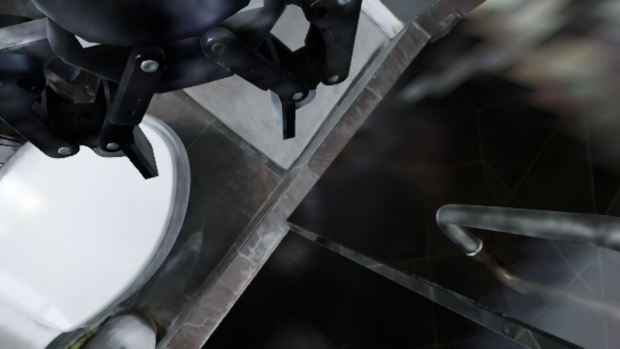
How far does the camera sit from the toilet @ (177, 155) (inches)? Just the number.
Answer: 36.5
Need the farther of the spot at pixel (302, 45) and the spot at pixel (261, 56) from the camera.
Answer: spot at pixel (302, 45)
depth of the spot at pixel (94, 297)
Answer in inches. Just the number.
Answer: 33.4
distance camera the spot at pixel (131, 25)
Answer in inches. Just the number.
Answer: 4.3
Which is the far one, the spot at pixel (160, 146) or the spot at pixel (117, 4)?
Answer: spot at pixel (160, 146)
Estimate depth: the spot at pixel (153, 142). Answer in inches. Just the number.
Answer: 35.0
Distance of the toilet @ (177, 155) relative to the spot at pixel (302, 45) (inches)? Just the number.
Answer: 25.8
